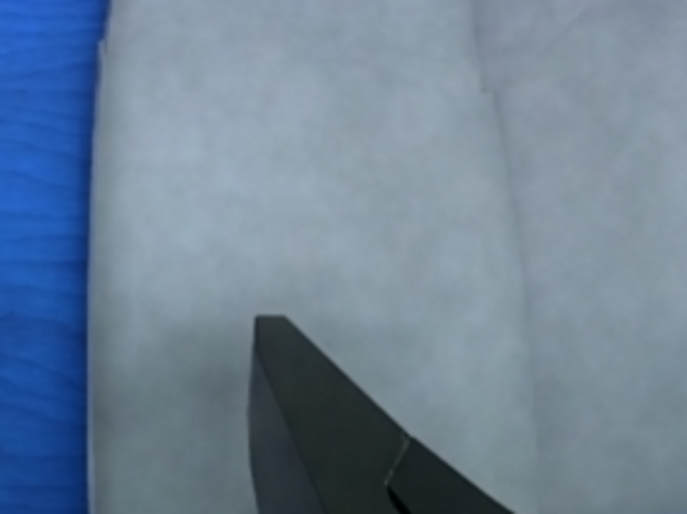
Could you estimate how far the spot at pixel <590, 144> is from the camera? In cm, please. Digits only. 10.9
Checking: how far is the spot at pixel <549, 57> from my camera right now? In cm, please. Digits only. 11.3
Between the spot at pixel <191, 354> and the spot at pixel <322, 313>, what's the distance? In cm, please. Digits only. 2.2
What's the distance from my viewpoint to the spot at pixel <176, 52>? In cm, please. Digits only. 10.8
